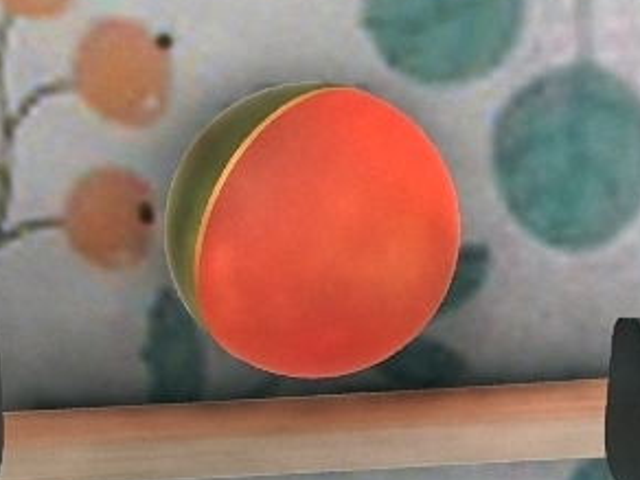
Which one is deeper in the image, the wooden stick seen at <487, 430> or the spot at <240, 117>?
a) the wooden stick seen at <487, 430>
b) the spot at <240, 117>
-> a
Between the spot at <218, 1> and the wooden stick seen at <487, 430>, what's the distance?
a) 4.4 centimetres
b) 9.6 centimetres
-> b
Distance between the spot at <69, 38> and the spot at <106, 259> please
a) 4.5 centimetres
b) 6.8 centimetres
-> a
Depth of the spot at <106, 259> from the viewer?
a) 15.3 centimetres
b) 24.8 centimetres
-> b
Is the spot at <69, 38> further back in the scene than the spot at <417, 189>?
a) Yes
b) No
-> a
